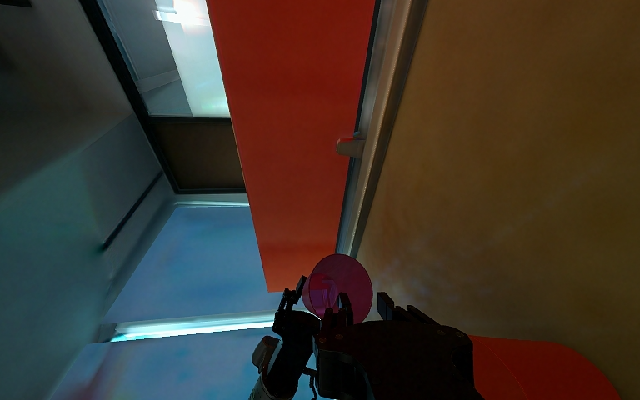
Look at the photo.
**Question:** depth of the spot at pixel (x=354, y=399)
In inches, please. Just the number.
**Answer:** 4.0

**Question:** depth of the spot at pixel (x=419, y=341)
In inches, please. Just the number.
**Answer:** 4.4

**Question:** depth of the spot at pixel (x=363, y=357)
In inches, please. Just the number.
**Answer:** 4.0

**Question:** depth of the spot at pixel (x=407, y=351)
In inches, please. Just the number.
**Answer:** 4.1

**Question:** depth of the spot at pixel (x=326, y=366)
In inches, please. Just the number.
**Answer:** 4.2

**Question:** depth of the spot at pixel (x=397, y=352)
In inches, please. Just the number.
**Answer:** 4.1

